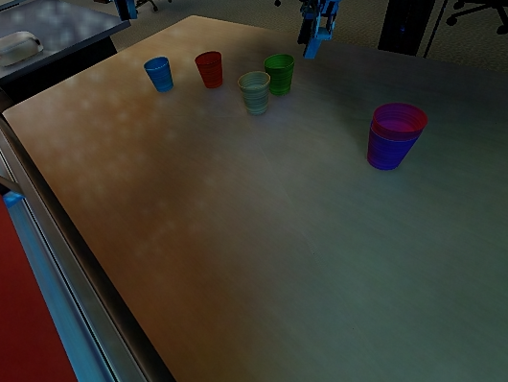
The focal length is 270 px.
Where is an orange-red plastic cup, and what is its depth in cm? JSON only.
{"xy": [205, 60], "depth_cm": 79.6}
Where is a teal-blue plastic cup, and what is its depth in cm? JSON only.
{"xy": [161, 83], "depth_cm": 81.4}
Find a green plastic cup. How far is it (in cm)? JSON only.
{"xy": [285, 68], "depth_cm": 64.8}
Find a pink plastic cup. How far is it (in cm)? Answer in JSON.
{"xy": [412, 122], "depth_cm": 45.7}
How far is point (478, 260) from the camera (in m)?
0.370
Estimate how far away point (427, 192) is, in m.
0.451
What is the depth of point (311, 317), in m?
0.361
